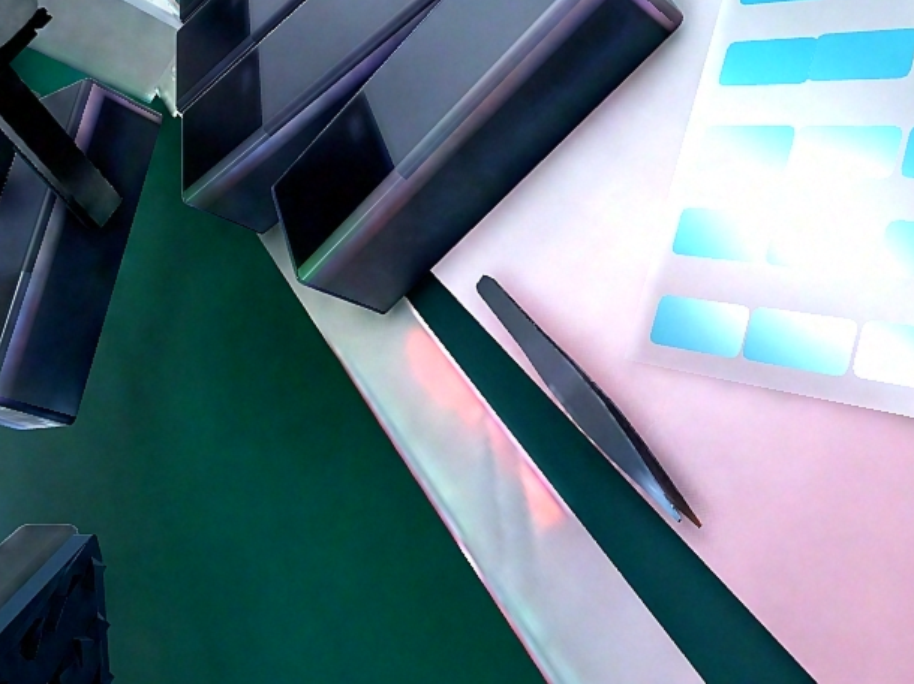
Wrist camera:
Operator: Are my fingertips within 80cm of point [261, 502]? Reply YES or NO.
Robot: YES
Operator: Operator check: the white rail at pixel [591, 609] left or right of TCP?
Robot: right
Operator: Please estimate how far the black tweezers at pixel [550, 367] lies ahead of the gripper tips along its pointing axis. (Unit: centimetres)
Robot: 22.2cm
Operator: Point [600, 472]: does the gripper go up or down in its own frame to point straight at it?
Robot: down
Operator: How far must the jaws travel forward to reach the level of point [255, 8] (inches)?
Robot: 15.0in
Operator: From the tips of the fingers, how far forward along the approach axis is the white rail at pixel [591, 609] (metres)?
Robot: 0.183m
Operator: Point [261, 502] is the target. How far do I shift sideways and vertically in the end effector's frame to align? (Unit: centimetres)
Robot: left by 11.9cm / down by 13.1cm
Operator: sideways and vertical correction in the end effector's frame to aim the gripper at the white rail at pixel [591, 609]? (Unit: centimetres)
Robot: right by 1.5cm / down by 10.4cm
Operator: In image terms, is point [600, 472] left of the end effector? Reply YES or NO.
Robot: NO
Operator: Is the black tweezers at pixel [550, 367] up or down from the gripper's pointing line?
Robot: down
